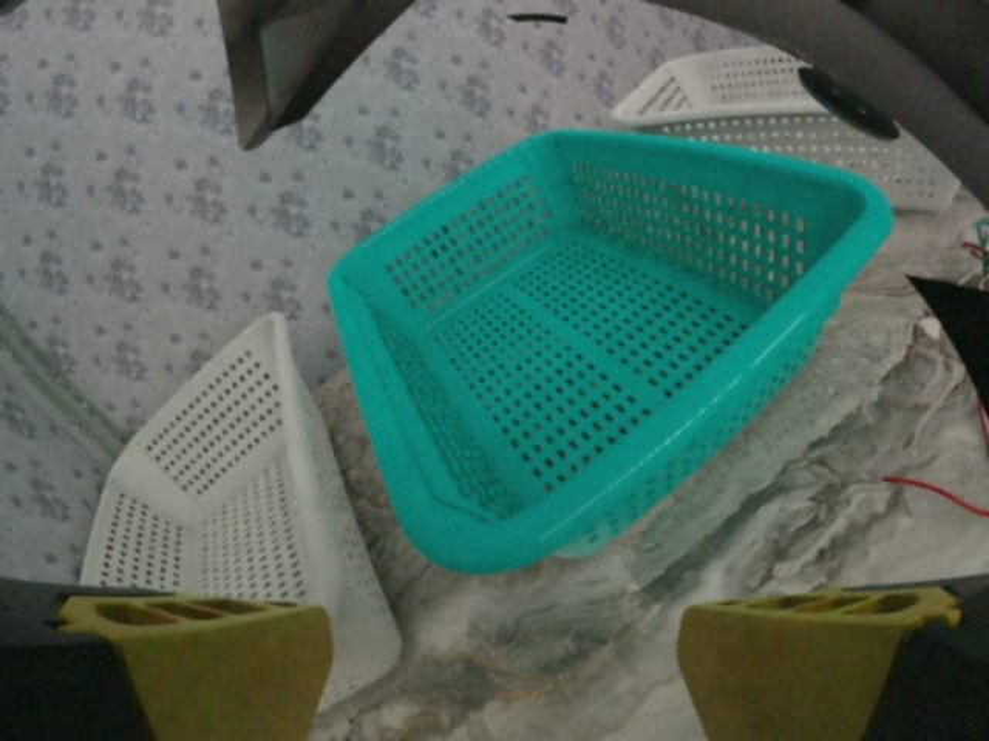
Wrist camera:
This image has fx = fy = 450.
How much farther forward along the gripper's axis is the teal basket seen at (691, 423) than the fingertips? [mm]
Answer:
Estimated 41 millimeters.
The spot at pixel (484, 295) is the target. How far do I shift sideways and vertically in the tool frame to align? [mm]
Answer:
Move the gripper 12 millimeters left and 138 millimeters up.
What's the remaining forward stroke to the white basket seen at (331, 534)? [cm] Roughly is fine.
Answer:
Looks like 8 centimeters.
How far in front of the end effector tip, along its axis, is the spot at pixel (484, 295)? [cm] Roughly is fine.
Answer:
35 centimeters along the approach axis.
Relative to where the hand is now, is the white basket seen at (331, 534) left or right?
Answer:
I'm going with left.
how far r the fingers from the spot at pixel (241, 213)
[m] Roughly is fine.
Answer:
0.43 meters from the fingertips.
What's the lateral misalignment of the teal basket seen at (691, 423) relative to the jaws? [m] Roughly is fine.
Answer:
Around 0.06 meters right.
